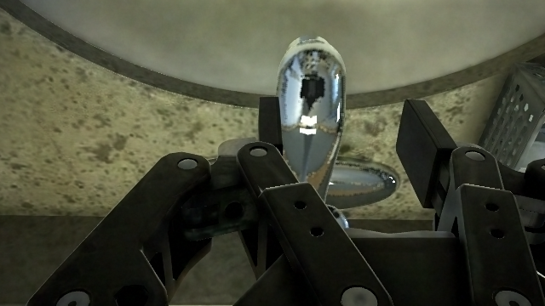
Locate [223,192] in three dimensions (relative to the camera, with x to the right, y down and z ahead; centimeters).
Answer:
(-1.3, 1.0, 12.2)

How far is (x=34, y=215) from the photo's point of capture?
1.200 ft

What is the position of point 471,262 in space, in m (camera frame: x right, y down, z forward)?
(0.037, 0.020, 0.089)

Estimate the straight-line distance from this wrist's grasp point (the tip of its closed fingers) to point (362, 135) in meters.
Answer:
0.152

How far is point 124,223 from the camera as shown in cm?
10.0

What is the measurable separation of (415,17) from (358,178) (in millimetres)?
127

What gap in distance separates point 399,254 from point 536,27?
264mm

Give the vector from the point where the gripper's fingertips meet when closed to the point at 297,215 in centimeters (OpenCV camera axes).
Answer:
(-1.8, 2.5, -7.8)

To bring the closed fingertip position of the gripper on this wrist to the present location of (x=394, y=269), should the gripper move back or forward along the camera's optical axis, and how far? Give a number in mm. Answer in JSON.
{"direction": "back", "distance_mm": 80}

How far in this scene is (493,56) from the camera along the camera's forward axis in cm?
30.7

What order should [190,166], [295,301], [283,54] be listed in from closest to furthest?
[295,301]
[190,166]
[283,54]

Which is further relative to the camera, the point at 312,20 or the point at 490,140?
the point at 312,20

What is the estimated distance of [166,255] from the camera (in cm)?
10.8

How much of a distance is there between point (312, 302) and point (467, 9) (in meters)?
0.308

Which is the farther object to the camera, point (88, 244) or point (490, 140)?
point (490, 140)

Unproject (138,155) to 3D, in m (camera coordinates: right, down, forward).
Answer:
(-0.092, 0.001, 0.329)

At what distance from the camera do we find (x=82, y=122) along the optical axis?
0.309m

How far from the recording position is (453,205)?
0.377ft

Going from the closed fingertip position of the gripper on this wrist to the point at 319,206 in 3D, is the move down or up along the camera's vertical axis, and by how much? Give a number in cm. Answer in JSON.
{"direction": "down", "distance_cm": 2.3}

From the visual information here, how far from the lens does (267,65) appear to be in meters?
0.338

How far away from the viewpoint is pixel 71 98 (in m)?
0.296

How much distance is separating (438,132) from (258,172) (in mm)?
63

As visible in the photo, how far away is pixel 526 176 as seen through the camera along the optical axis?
127 millimetres

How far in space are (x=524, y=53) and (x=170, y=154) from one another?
0.255 meters

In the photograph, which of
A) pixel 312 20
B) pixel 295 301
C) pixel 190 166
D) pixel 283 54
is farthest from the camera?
pixel 312 20

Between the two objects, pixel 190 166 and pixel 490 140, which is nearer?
pixel 190 166

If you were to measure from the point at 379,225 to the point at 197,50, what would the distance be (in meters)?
0.192
